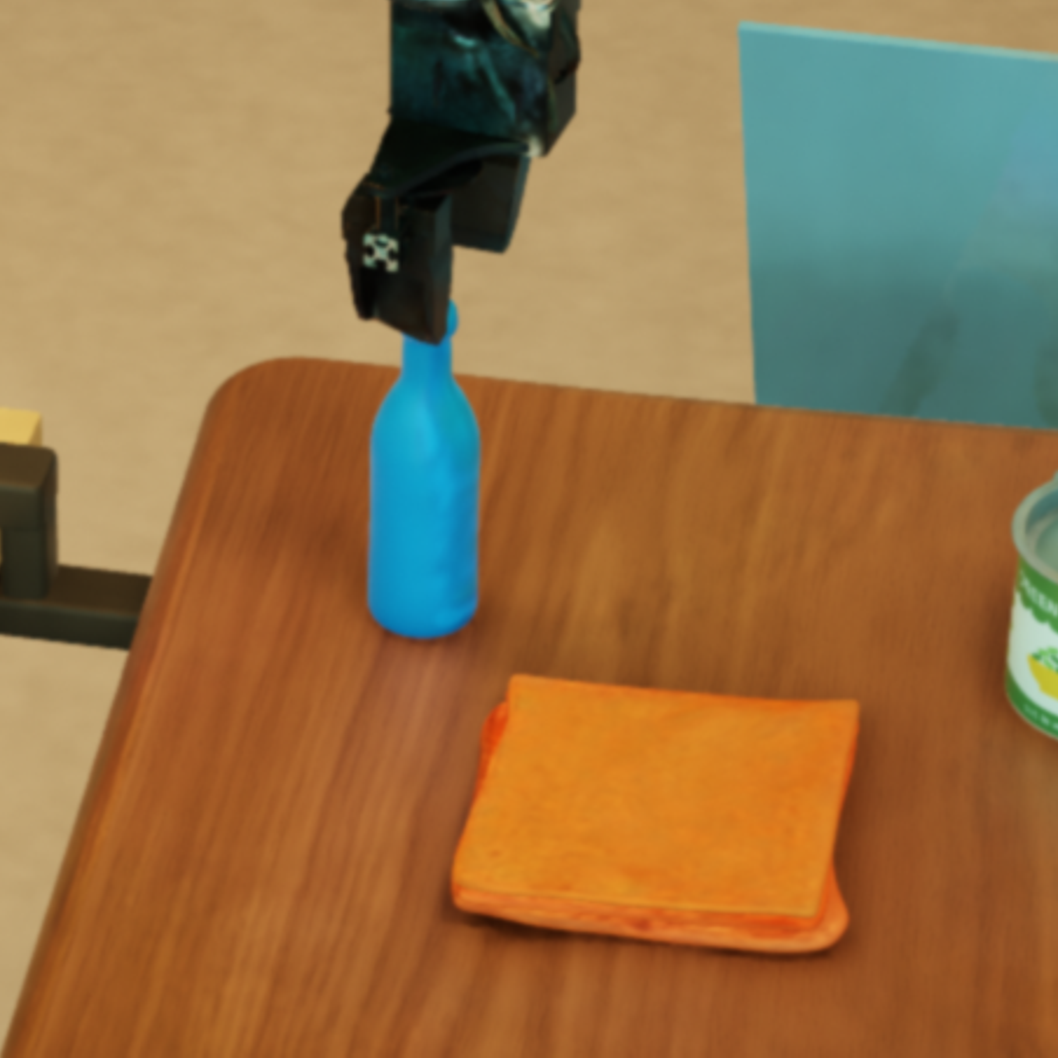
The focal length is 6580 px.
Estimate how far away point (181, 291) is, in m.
3.38
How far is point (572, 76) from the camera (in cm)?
184.1
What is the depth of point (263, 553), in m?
1.97
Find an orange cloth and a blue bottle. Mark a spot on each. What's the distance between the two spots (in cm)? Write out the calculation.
Orange cloth: pixel (551, 839), depth ≈ 183.2 cm
Blue bottle: pixel (443, 584), depth ≈ 192.2 cm
Offset in the image plane ≈ 7.3 cm
Depth offset = 192.2 - 183.2 = 9.0 cm
Distance = √(offset in the image plane² + depth offset²) = √(7.3² + 9.0²) = 11.6 cm
